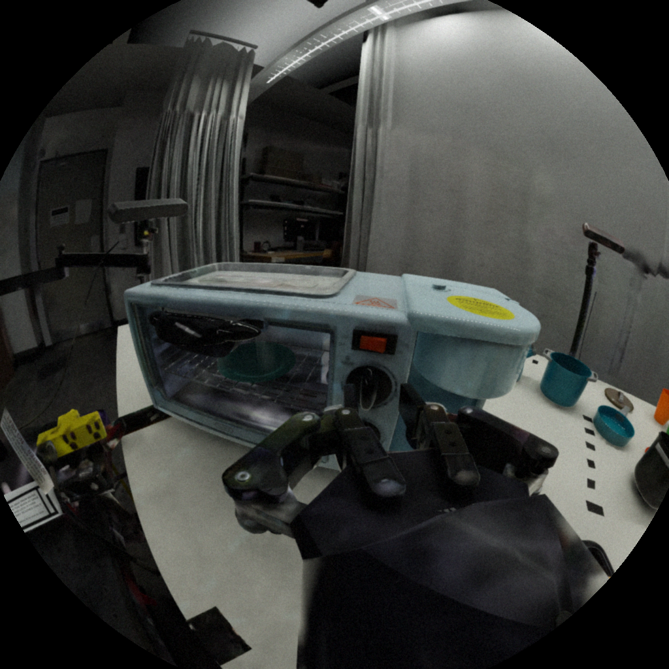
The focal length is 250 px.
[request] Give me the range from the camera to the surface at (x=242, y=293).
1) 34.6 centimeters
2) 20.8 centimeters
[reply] 2
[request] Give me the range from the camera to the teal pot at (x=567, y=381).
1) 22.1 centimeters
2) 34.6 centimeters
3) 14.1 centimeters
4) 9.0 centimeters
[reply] 2
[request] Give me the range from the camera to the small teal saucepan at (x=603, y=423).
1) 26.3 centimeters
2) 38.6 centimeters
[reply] 1
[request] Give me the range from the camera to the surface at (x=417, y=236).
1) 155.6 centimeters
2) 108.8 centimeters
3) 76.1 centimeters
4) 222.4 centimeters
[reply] 2
